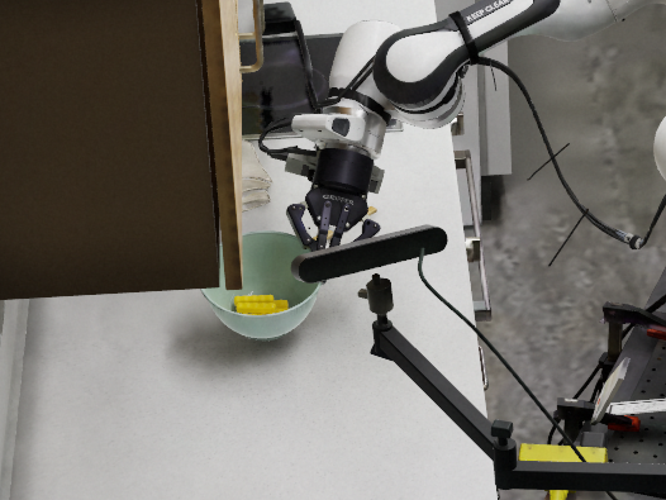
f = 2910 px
[request] The wooden cabinet door near (226, 119) and the surface at (294, 162): distance (feet)? Number only.
[reply] 3
[request] Estimate, in the real 3D scene, the distance from the surface at (272, 408) to the surface at (512, 327). (Unit: feet) Number only.
[reply] 6
[request] Give me the range from the camera to the wooden cabinet door near (226, 119). (Unit: feet) Number only.
[reply] 10
[request] Let me know the depth of the surface at (272, 408). (Unit: feet) Number only.
[reply] 12
